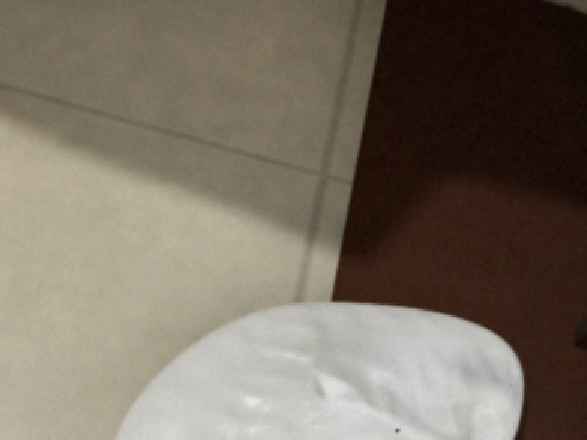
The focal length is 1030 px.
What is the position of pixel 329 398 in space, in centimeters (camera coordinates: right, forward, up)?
(3.9, 111.1, -19.3)

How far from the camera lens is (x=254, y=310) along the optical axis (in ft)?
4.07

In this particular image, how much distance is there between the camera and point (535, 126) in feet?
4.79

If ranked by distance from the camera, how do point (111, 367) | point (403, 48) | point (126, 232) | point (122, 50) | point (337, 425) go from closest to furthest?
point (337, 425), point (111, 367), point (126, 232), point (122, 50), point (403, 48)

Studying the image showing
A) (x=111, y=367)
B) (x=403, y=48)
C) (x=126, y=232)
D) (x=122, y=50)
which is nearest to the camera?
(x=111, y=367)

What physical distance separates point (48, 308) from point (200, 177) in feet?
0.83

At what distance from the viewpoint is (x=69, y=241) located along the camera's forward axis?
1235 millimetres

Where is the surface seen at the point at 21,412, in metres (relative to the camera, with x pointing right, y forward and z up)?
(-0.291, 1.127, -0.207)

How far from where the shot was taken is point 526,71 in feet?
4.94

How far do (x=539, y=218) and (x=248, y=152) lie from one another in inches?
15.87

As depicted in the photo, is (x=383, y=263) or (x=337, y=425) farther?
(x=383, y=263)

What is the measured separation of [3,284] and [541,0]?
907 mm

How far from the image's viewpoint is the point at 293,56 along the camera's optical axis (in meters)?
1.44

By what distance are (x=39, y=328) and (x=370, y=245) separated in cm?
41.3

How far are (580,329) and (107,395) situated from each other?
0.59m

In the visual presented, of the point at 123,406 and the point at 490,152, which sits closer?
the point at 123,406

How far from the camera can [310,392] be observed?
1.11 metres

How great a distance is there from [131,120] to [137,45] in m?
0.12

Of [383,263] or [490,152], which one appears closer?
[383,263]

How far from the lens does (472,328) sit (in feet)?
3.96

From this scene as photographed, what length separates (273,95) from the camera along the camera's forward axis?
4.584 ft

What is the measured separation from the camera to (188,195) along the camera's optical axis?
129.6 cm

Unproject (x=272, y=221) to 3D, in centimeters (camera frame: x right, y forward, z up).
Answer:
(-2.6, 130.3, -0.2)
